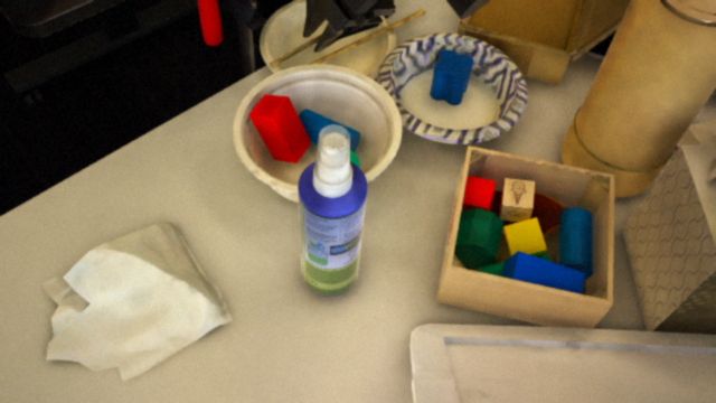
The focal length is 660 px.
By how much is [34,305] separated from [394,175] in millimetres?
343

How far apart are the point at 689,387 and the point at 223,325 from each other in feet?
1.200

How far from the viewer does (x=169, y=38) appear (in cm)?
181.3

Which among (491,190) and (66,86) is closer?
(491,190)

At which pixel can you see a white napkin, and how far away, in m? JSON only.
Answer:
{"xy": [151, 318], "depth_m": 0.550}

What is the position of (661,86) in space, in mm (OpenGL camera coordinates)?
(237, 89, -516)

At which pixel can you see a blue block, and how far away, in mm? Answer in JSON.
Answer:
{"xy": [455, 78], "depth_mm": 667}

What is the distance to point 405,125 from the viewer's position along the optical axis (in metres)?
0.638

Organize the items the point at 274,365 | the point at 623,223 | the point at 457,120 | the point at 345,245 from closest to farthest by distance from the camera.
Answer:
the point at 345,245 < the point at 274,365 < the point at 623,223 < the point at 457,120

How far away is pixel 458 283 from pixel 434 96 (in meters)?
0.239

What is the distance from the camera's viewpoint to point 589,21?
0.700 metres

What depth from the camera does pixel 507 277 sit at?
539mm

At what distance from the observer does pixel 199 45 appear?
5.912 feet

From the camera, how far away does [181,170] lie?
2.117 feet

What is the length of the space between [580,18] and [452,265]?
1.171 feet

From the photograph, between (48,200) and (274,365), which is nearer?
(274,365)

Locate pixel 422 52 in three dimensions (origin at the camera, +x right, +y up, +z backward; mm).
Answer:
(69, 160, -708)

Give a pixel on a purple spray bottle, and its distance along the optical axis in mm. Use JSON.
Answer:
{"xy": [339, 260], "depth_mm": 518}

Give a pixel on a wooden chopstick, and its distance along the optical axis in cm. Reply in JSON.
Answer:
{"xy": [307, 44], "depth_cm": 71.6}

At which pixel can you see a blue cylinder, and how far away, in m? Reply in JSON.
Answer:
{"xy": [572, 227], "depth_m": 0.584}

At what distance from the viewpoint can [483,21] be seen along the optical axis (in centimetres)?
77.3

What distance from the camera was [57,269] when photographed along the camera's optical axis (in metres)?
0.582
